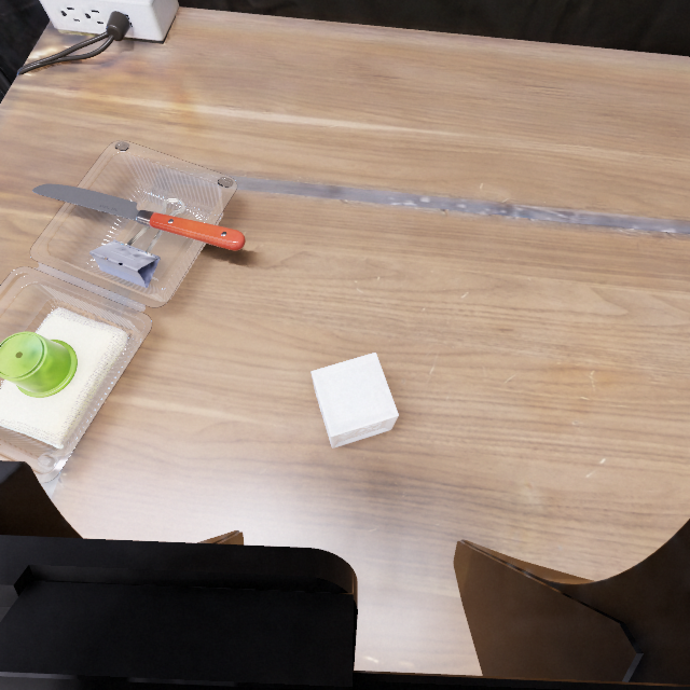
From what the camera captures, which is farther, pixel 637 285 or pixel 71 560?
pixel 637 285

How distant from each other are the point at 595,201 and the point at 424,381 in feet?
0.90

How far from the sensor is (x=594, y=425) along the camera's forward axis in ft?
1.24

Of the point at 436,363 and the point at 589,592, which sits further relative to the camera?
the point at 436,363

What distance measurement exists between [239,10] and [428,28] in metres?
0.24

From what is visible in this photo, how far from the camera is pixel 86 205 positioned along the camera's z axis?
1.331 feet

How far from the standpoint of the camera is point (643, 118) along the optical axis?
0.51m

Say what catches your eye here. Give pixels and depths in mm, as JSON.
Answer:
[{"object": "white cube", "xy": [362, 392], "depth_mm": 333}, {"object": "small green cup", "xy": [41, 378], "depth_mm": 344}, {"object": "knife", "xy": [212, 233], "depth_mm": 382}, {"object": "white power outlet box", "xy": [86, 15], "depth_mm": 531}, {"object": "binder clip", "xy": [143, 268], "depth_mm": 421}]

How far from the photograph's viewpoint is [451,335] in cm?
40.8

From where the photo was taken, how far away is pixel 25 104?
0.51 m

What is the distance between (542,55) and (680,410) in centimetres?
44.6

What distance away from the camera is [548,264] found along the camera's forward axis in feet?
1.43

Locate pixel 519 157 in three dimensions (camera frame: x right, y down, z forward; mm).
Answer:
(190, -204, 487)

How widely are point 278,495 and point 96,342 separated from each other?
20.1cm

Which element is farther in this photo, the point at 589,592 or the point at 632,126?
the point at 632,126

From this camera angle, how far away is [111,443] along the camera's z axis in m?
0.37

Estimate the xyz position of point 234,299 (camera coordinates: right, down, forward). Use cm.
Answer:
(-10.4, -4.3, 42.1)

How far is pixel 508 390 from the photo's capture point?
15.33 inches
